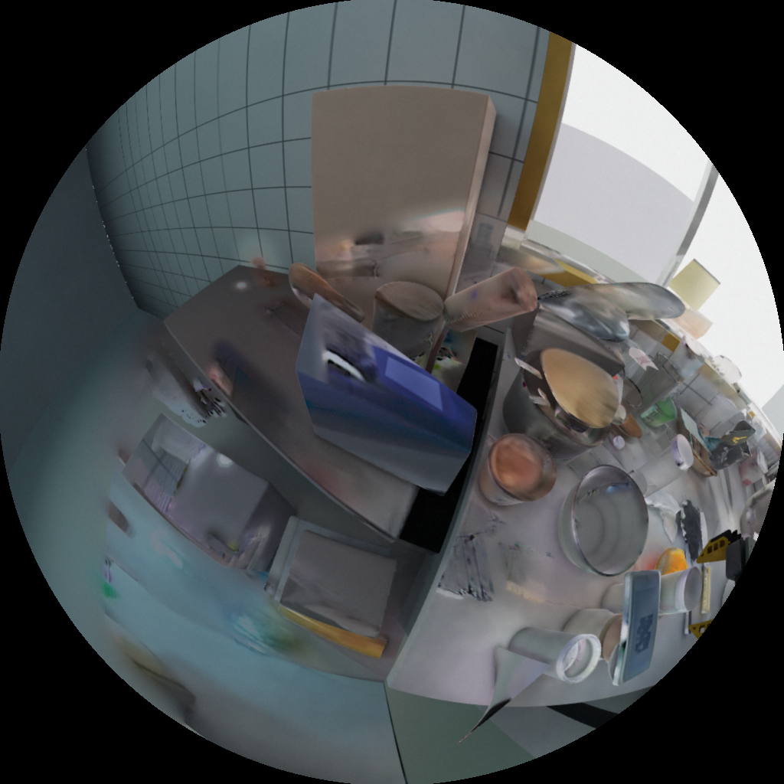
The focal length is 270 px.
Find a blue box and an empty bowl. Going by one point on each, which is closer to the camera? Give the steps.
Blue box: at (408, 413), depth ≈ 32.1 cm
Empty bowl: at (605, 521), depth ≈ 35.7 cm
Comparison: 32.1 < 35.7
Closer to the camera: blue box
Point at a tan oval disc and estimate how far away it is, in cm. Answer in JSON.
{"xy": [575, 387], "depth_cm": 36.2}
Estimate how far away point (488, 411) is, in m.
0.533
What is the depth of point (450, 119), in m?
0.260
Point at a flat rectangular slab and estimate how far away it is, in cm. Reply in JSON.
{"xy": [632, 579], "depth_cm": 18.5}
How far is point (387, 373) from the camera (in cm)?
35.7
